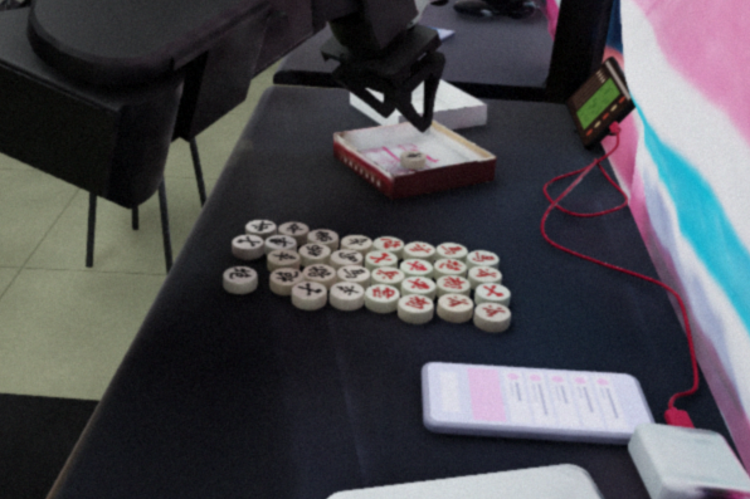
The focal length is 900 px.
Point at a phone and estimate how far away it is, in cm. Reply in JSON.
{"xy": [509, 406], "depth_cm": 56.2}
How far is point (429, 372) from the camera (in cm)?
59.1
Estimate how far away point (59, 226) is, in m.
2.408
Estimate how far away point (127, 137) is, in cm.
51.0
